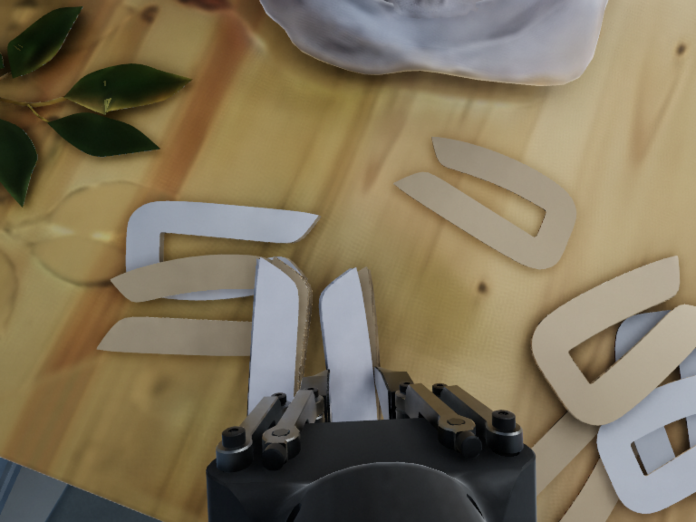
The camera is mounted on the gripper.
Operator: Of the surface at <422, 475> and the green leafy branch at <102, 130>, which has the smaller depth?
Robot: the surface at <422, 475>
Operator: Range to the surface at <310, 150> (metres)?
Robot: 0.282 metres
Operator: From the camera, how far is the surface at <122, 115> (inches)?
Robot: 11.0 inches
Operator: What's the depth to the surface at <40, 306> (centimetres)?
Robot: 26.0 centimetres
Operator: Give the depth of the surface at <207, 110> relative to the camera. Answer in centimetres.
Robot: 28.2 centimetres
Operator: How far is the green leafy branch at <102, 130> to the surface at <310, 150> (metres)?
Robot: 0.141 metres
